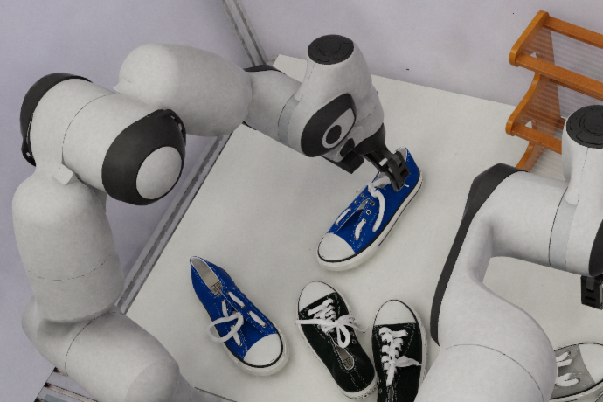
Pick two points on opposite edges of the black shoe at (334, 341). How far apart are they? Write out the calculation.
Physical size ≈ 8.7 cm
Opposite edges: (315, 356), (356, 326)
Size in pixels = sqrt((356 - 315)^2 + (356 - 326)^2) = 51 px
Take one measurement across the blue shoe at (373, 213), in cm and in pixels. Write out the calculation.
Physical size ≈ 8.6 cm
Opposite edges: (353, 199), (393, 228)
Size in pixels = sqrt((393 - 353)^2 + (228 - 199)^2) = 49 px
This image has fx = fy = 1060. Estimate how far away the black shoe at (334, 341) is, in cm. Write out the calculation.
Distance = focal length * physical size / size in pixels = 1060 * 8.7 / 51 = 180.8 cm
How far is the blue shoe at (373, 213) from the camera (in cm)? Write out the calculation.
Distance = focal length * physical size / size in pixels = 1060 * 8.6 / 49 = 186.0 cm
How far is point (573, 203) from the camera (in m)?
1.112
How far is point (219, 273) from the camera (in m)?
1.828
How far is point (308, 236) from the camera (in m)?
1.907
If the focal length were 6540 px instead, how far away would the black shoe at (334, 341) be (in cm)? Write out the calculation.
Distance = focal length * physical size / size in pixels = 6540 * 8.7 / 51 = 1115.6 cm
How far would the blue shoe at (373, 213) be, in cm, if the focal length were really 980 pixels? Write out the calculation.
Distance = focal length * physical size / size in pixels = 980 * 8.6 / 49 = 172.0 cm
